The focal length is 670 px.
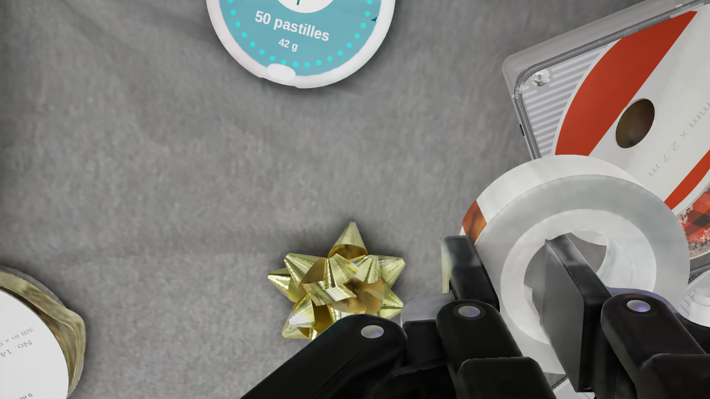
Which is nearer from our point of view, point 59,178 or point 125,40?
point 125,40

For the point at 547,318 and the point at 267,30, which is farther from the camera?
the point at 267,30

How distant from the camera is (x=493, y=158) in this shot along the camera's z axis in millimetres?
317

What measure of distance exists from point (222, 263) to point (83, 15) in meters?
0.132

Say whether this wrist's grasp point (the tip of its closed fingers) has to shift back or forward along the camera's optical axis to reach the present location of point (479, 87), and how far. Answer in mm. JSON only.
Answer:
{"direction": "forward", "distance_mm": 138}

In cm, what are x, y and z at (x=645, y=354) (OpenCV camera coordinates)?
(4.6, 2.5, 10.6)

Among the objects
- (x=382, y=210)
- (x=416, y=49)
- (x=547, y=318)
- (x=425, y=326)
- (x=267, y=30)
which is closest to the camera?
(x=425, y=326)

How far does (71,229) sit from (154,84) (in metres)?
0.085

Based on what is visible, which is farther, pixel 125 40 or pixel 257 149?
pixel 257 149

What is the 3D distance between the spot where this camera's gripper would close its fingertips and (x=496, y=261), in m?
0.010

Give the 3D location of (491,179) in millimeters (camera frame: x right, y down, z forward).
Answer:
(65, -9, 320)

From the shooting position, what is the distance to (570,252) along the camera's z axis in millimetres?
150

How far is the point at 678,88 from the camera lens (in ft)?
0.783

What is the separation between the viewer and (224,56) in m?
0.300

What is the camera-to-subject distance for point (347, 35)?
0.908ft

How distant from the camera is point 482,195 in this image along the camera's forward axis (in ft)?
0.561

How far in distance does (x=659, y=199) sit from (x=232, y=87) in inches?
7.95

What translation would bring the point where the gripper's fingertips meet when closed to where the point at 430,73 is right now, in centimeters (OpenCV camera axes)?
(-0.3, -7.5, 13.6)

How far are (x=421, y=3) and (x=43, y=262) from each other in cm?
22.3

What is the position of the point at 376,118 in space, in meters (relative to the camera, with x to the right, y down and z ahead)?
(0.010, -0.038, 0.311)

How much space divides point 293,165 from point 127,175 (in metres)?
0.080

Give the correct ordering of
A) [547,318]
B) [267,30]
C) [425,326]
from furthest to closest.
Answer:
[267,30] → [547,318] → [425,326]

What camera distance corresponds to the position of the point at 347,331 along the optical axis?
11.7 cm

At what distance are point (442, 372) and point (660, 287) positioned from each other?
0.073 meters

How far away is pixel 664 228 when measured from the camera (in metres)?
0.156

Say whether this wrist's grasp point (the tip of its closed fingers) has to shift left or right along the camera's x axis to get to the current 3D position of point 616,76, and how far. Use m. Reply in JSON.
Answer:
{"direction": "right", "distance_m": 0.070}

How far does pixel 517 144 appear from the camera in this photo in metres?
0.316
